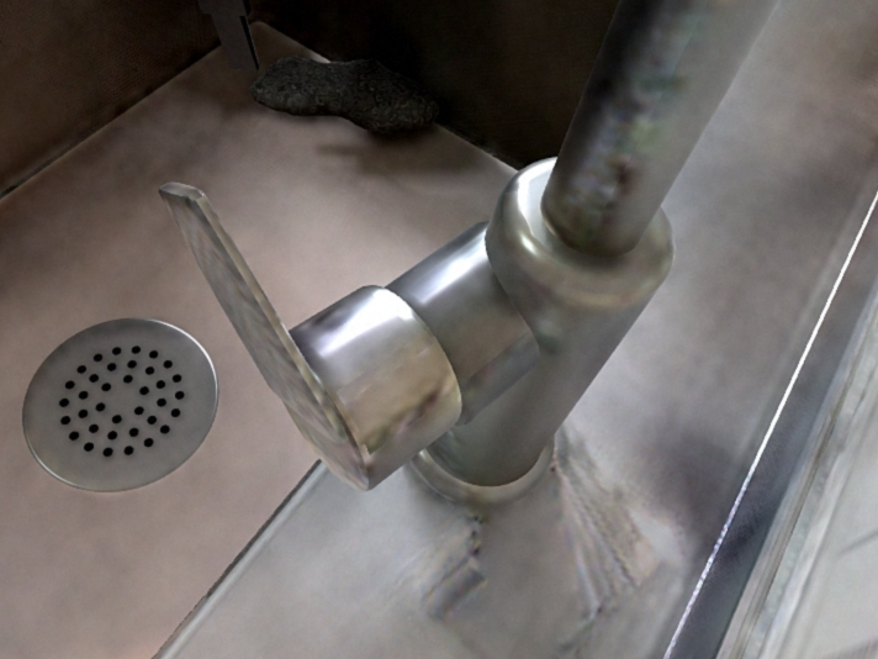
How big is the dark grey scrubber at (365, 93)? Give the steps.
True size ~ 14.0 cm
Edges: (264, 73), (438, 108)
Apparent size = sqrt((438 - 264)**2 + (108 - 73)**2) = 177 px
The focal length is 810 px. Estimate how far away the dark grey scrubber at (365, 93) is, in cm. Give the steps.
Distance from the camera = focal length * true size / apparent size = 810 * 14.0 / 177 = 64.1 cm
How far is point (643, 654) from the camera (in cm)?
24.1
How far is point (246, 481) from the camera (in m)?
0.462
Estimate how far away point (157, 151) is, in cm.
60.4
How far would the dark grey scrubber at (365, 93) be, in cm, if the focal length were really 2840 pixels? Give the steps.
Distance from the camera = focal length * true size / apparent size = 2840 * 14.0 / 177 = 224.6 cm
